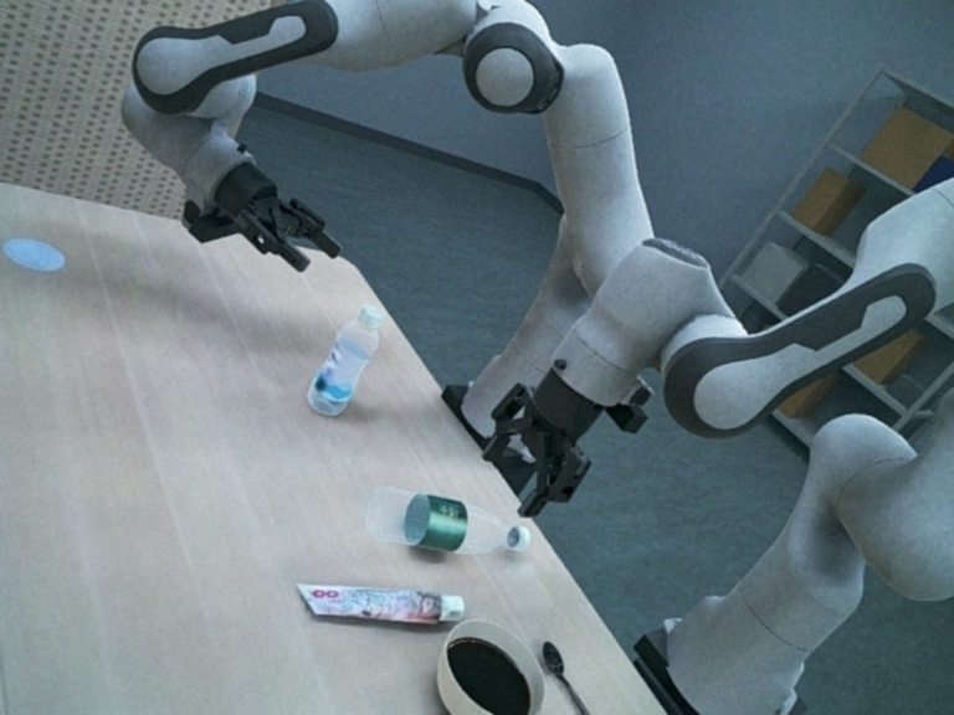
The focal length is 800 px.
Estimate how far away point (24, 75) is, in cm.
154.8
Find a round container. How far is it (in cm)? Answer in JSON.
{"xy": [493, 670], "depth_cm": 83.7}
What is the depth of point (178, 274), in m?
1.23
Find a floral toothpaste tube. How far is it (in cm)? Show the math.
Location: (358, 603)
Opposite edges: (305, 599), (441, 607)
Apparent size = √((441 - 305)² + (607 - 599)²) = 136 px
True size ≈ 15.0 cm
Depth = focal length × true size / apparent size = 800 × 15.0 / 136 = 88.2 cm
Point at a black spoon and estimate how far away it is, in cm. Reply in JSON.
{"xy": [554, 659], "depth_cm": 94.2}
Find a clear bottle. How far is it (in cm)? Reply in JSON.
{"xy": [431, 526], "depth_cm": 95.6}
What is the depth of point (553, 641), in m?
0.97
